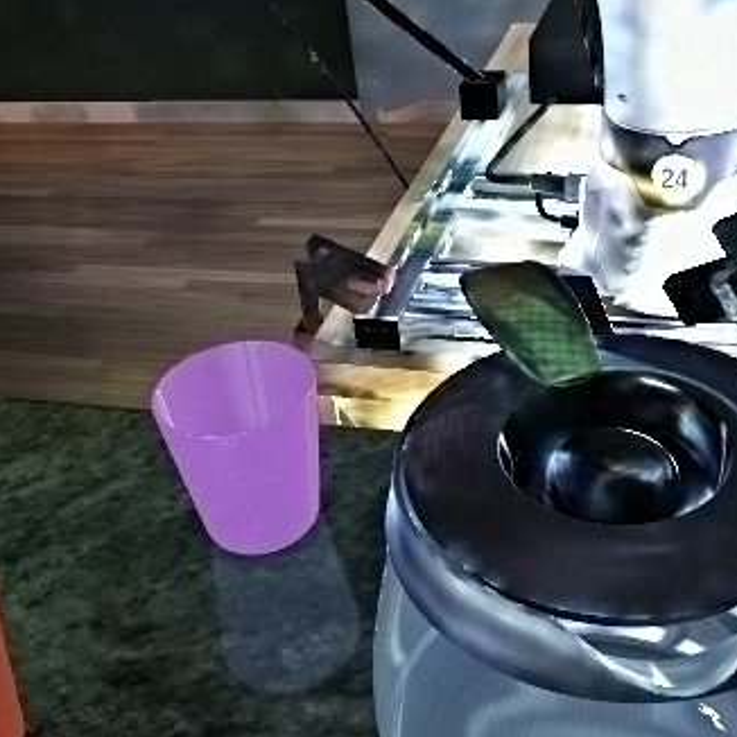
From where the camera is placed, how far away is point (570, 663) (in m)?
0.219

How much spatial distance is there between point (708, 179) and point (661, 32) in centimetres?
11.1

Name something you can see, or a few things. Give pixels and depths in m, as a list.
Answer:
- black coffee carafe lid [645,466]: 0.257 m

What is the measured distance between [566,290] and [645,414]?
6.0cm

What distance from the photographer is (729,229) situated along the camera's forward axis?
396 millimetres

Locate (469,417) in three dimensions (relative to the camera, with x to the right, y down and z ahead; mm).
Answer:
(30, 14, 278)

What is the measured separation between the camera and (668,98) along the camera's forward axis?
0.634m

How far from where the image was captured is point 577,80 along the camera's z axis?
120.1 cm

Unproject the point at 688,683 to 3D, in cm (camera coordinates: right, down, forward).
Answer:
(6.9, 6.7, 20.4)

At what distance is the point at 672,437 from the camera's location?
277 mm

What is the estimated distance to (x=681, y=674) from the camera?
210 millimetres

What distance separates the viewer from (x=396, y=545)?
261mm

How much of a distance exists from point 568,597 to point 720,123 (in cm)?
51.9

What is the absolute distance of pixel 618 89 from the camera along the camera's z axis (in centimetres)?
65.9
